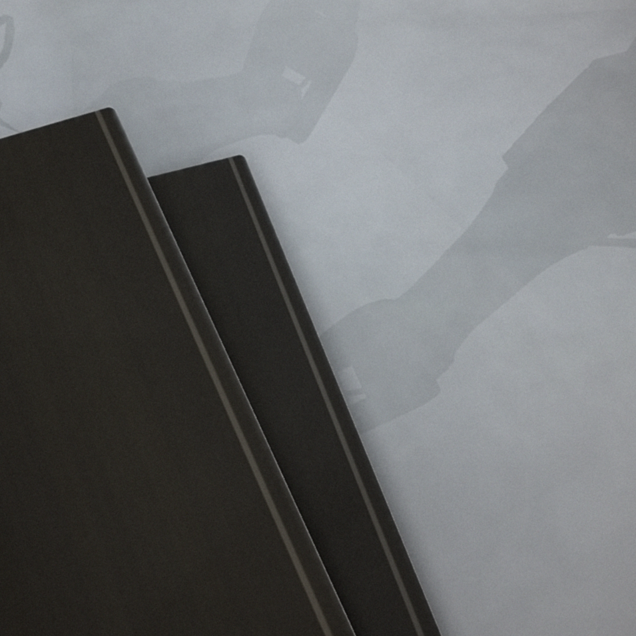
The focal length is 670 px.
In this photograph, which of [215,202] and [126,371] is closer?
[126,371]

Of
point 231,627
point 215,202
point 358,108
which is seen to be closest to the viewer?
point 231,627

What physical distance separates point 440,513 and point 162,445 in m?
0.089

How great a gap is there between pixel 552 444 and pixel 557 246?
73 mm

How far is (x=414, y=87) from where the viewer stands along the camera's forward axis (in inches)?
10.46

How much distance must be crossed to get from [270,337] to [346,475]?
4.3 cm

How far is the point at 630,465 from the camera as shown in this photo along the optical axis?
0.678ft

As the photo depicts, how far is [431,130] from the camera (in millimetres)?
257

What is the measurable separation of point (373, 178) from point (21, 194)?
12.2 centimetres

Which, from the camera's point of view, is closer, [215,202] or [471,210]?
[215,202]

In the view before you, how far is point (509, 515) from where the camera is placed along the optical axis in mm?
197

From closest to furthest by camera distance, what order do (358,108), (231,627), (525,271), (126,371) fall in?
(231,627)
(126,371)
(525,271)
(358,108)

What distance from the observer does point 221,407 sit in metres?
0.152

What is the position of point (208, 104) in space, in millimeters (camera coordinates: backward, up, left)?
(-253, 81, 41)

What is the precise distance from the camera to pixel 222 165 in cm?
21.1

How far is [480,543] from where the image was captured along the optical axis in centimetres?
19.3

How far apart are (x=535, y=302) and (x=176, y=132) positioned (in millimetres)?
141

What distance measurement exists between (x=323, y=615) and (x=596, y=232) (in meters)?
0.172

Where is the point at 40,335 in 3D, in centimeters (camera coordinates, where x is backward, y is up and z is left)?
(-15.5, -0.4, 6.4)

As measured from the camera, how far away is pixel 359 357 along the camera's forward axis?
0.703 ft

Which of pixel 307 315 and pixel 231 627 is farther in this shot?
pixel 307 315

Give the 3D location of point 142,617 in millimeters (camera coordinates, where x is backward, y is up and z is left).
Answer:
(-132, -59, 34)

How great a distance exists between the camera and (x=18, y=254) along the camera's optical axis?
16.4 centimetres
